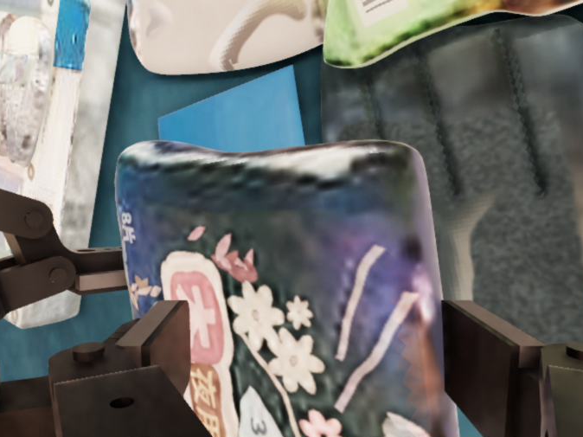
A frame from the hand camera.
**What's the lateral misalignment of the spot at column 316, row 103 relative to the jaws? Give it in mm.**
I'd say 13 millimetres right.

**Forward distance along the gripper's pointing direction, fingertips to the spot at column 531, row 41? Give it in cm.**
Close to 9.3 centimetres.

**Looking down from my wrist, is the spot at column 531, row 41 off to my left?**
no

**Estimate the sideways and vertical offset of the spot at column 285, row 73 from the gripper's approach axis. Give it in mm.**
It's 4 millimetres left and 99 millimetres up in the gripper's frame.

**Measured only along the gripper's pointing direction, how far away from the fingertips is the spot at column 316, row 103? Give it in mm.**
I'd say 156 millimetres.

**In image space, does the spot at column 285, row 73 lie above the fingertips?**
Yes.

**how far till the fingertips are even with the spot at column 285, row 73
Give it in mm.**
Estimated 153 millimetres.

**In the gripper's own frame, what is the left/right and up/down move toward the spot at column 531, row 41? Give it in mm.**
The alignment correction needed for the spot at column 531, row 41 in gripper coordinates is 99 millimetres right and 99 millimetres up.

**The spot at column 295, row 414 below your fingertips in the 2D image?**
Yes.

